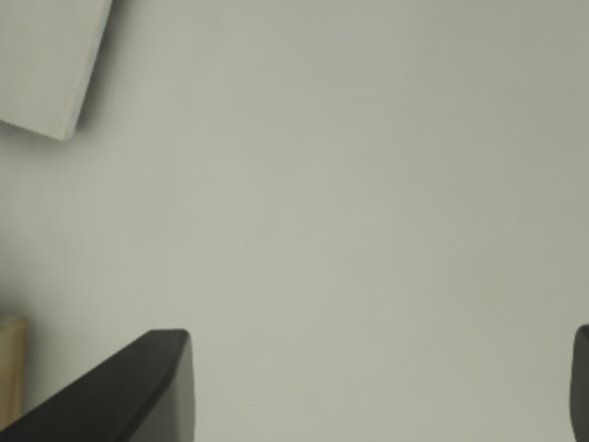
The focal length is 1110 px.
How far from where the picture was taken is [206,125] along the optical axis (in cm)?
24.0

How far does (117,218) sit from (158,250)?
1.2cm

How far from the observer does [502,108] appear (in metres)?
0.23

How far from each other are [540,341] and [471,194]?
1.31 inches

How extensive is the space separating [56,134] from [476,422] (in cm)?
10.8

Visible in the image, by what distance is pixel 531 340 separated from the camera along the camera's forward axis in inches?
8.99

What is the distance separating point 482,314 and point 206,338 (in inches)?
2.39

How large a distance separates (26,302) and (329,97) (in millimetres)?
86

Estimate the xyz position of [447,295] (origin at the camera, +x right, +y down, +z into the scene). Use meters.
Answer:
(0.032, 0.016, 0.232)

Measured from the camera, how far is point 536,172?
0.738 ft

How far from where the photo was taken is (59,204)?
9.87 inches

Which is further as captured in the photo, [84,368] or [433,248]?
[84,368]

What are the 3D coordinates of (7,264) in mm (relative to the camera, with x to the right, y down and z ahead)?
(-67, 10, 255)

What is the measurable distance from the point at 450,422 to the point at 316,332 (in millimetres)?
34

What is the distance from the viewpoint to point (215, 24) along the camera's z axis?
0.780 feet

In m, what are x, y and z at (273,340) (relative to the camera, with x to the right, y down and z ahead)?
(-0.004, 0.026, 0.242)

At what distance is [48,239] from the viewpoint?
0.25m

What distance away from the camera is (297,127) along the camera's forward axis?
0.24 metres

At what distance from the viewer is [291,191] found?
237mm
